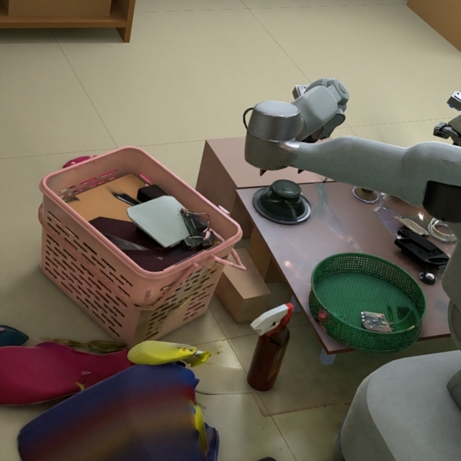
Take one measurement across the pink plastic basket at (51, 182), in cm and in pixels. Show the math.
Physical span ~ 48.3 cm
Edge pixels: (58, 170), (206, 307)
Span in pixels = sqrt((206 - 58)**2 + (307 - 170)**2) = 202 px
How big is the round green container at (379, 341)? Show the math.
Physical span ~ 28.0 cm
Edge pixels: (310, 289), (424, 317)
Span in pixels = sqrt((424 - 310)**2 + (317 - 289)**2) = 117 px
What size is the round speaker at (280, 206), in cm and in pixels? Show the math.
Physical span ~ 11.7 cm
Edge pixels: (262, 216), (303, 194)
Span in pixels = sqrt((303 - 262)**2 + (216 - 194)**2) = 47 px
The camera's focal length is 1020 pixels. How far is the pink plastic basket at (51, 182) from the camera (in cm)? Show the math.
Depth = focal length * physical span / span in pixels = 1020 * 48.3 / 202 = 243.9 cm
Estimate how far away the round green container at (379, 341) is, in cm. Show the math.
Depth = focal length * physical span / span in pixels = 1020 * 28.0 / 117 = 244.1 cm
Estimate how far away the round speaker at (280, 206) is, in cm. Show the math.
Depth = focal length * physical span / span in pixels = 1020 * 11.7 / 47 = 253.9 cm
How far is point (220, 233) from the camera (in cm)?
244.5
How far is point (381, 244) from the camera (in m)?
2.565
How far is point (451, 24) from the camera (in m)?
3.944
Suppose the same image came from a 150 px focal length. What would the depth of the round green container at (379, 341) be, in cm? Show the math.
Depth = focal length * physical span / span in pixels = 150 * 28.0 / 117 = 35.9 cm
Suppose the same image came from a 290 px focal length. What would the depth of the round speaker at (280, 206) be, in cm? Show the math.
Depth = focal length * physical span / span in pixels = 290 * 11.7 / 47 = 72.2 cm
